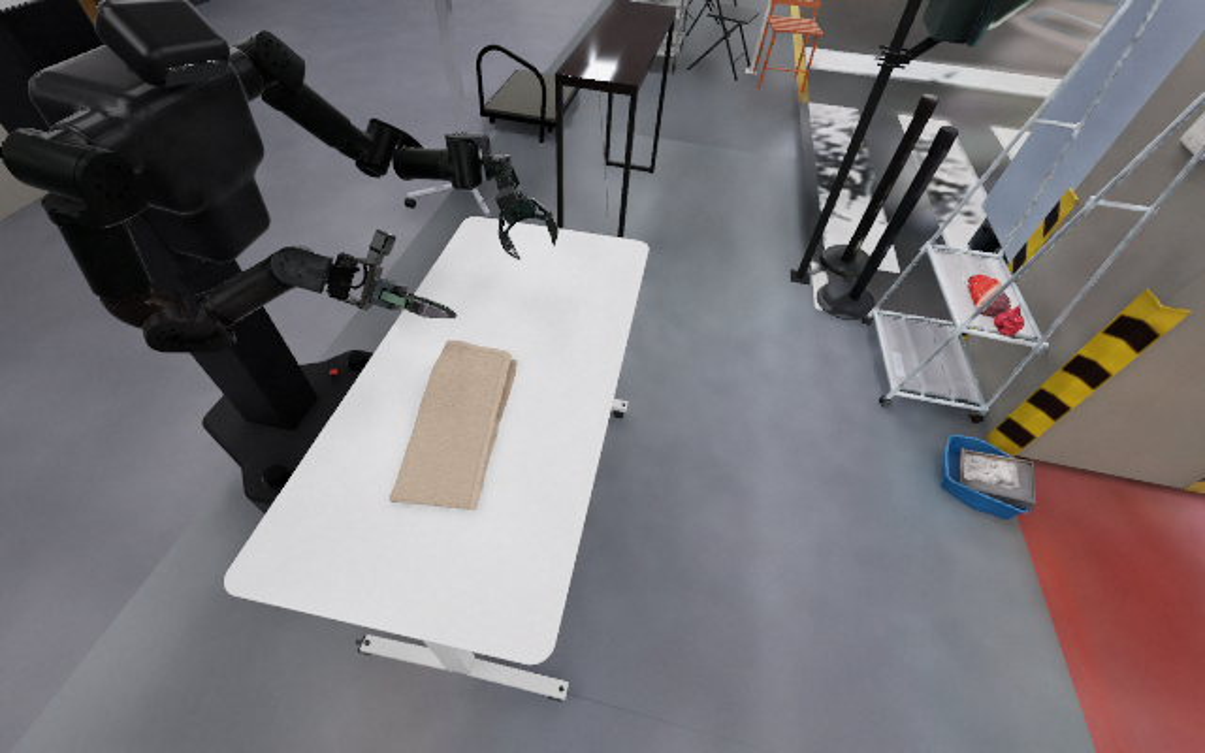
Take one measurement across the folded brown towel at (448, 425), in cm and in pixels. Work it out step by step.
True size ≈ 17.5 cm
Edges: (416, 416), (494, 439)
Apparent size = √((494 − 416)² + (439 − 416)²) = 81 px
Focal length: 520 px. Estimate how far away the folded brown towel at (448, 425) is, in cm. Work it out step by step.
Distance from the camera = focal length × true size ÷ apparent size = 520 × 17.5 ÷ 81 = 112.3 cm
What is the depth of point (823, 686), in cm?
153.4
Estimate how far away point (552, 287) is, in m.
1.440
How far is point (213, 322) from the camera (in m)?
1.012
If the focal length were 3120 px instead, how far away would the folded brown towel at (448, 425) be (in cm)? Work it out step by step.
Distance from the camera = focal length × true size ÷ apparent size = 3120 × 17.5 ÷ 81 = 674.1 cm
